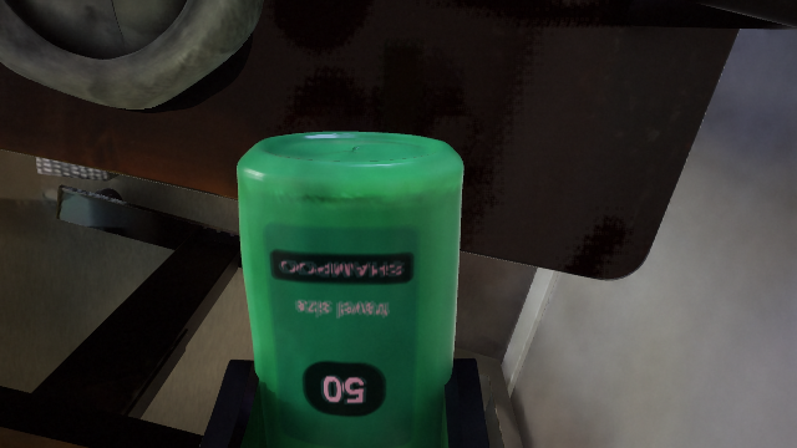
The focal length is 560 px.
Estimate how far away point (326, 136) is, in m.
0.10
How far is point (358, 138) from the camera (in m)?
0.10
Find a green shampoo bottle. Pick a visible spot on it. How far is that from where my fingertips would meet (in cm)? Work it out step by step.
Where the fingertips would meet: at (356, 387), depth ≈ 12.1 cm
Green shampoo bottle: at (355, 372), depth ≈ 10.0 cm
Ahead = object depth - fingertip depth = 10.0 - 12.1 = -2.1 cm
Right of the fingertips ≈ 0.1 cm
Down from the fingertips ≈ -0.9 cm
Distance = √(ahead² + right² + down²) = √((-2.1)² + 0.1² + (-0.9)²) = 2.3 cm
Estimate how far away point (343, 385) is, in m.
0.10
